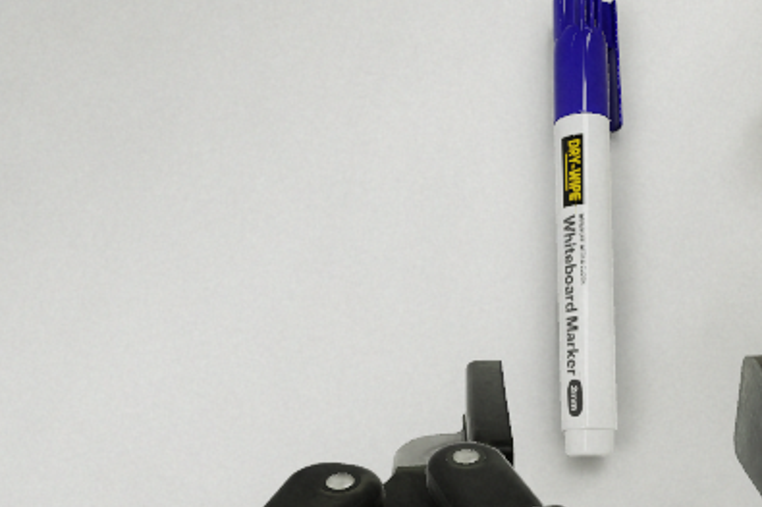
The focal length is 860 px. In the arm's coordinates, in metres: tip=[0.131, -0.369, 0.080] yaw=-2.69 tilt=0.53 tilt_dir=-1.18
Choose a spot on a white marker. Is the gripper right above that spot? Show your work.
White marker: at (575, 240)
Going straight down, the gripper lands at: (571, 415)
Gap right in the picture ≈ 0.003 m
Gap up in the picture ≈ 0.047 m
Picture right, in the arm's axes = (cos(yaw), sin(yaw)) = (cos(-2.69), sin(-2.69)) = (-0.900, -0.436)
Picture up, in the arm's axes = (-sin(yaw), cos(yaw)) = (0.436, -0.900)
Move = gap right * picture right + gap up * picture up = 0.003 * (-0.900, -0.436) + 0.047 * (0.436, -0.900) = (0.018, -0.044) m
New position = tip + move = (0.131, -0.369) + (0.018, -0.044) = (0.149, -0.413) m
Length of the move = sqrt(0.018^2 + (-0.044)^2) = 0.048 m
Lined up (within 0.02 m)? 0.048 >= 0.02, so no
